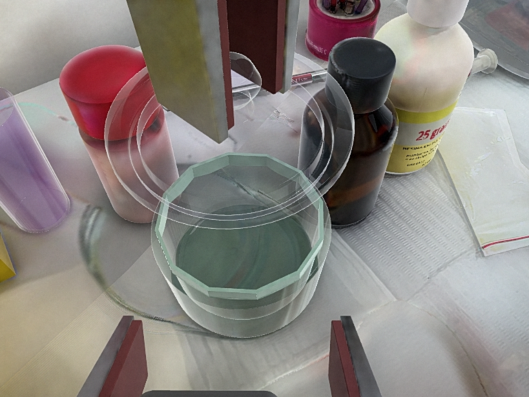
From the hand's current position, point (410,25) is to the right.
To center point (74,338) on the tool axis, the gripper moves 72 mm left and 23 mm down.
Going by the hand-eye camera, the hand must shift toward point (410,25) up.
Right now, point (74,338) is 83 mm from the gripper tips.
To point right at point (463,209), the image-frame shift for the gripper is up.
